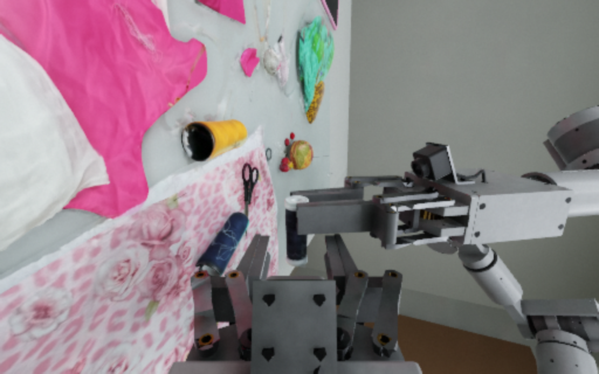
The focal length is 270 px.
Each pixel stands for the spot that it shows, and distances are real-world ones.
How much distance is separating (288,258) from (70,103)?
0.218 meters

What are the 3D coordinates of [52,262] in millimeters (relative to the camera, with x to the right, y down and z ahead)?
(-201, 61, 216)

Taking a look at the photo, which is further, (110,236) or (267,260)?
(110,236)

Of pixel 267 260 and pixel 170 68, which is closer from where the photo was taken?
pixel 267 260

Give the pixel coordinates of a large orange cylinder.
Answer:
(199, 149)

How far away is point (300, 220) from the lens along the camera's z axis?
0.658 feet

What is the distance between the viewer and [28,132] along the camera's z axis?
16.9 centimetres

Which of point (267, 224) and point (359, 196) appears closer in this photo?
point (359, 196)

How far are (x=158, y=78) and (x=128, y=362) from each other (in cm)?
30.9

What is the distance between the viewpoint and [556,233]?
0.218 metres

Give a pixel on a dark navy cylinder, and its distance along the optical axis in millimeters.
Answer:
[238,226], 411 millimeters

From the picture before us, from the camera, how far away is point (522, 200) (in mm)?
203

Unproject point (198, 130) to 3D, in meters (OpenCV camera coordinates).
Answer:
(-0.132, -0.074, 0.346)

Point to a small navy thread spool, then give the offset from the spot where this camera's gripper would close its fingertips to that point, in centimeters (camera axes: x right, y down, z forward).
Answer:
[294,248], offset (-0.3, 0.2, 0.3)

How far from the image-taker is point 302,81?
2.150 ft

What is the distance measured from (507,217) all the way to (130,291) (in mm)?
360

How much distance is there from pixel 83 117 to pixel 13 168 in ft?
0.259

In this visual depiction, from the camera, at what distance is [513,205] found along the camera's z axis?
7.98 inches

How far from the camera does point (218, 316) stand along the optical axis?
0.154m

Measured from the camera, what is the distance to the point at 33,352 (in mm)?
210

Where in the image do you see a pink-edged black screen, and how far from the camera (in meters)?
(331, 13), 0.835 meters

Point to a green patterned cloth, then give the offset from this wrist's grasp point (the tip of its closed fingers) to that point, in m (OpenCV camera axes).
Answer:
[321, 60], offset (0.057, -0.373, 0.458)
